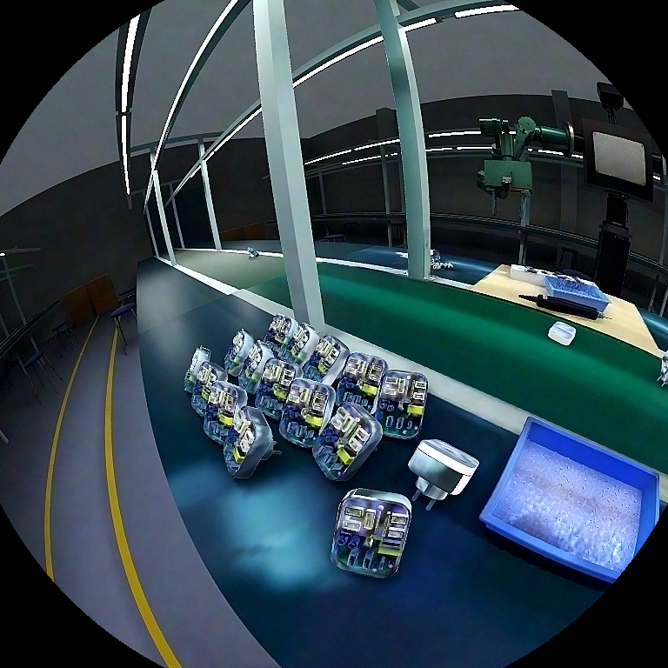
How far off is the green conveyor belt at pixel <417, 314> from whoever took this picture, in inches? 23.5 in.
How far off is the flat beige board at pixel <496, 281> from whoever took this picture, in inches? 28.9 in.
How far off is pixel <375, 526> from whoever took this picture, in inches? 6.4 in.
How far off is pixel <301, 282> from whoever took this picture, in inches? 19.4 in.
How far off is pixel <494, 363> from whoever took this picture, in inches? 15.8 in.
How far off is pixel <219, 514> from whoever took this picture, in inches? 8.7 in.
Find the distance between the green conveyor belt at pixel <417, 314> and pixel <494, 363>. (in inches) 9.3 in.
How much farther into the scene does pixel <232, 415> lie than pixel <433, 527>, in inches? 4.4 in.
